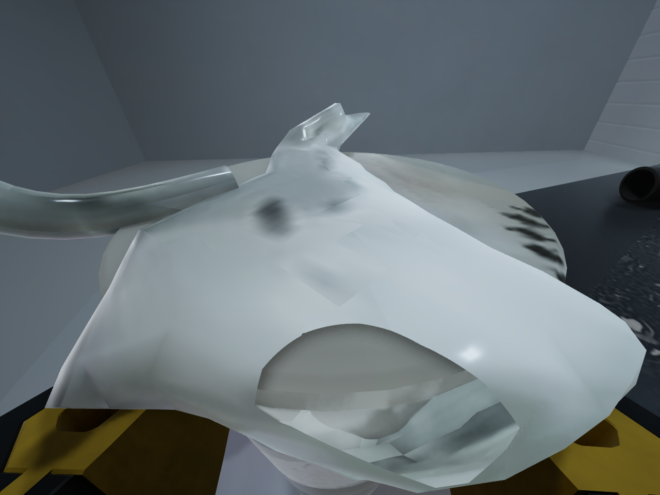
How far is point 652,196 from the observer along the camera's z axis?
210 mm

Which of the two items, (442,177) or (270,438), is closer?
(270,438)

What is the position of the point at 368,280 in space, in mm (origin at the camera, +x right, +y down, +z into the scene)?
(3, 3, 20)

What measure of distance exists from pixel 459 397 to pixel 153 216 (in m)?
0.06

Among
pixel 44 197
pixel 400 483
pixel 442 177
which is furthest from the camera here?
pixel 442 177

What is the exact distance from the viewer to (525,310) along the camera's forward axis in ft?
0.06

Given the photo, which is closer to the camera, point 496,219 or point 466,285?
point 466,285

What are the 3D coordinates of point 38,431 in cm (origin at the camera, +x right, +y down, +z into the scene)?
(-5.0, 3.2, 4.1)

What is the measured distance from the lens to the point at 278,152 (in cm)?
7.4

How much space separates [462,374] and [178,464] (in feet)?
0.23

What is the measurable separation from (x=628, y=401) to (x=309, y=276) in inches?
2.80

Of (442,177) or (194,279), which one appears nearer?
(194,279)

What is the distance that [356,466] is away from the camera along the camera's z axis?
1.5 centimetres

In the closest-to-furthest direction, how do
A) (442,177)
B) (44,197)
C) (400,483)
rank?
(400,483) < (44,197) < (442,177)

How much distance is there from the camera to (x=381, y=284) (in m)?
0.02

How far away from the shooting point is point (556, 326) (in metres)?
0.02

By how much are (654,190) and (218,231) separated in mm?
347

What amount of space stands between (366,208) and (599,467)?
0.165 ft

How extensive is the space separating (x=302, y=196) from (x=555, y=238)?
4.0 cm

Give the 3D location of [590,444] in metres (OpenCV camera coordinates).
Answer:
(0.049, 0.037, 0.045)

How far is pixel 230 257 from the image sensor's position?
0.084 feet

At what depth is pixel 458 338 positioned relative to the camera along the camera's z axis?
16 millimetres

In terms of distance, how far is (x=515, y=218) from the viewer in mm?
42
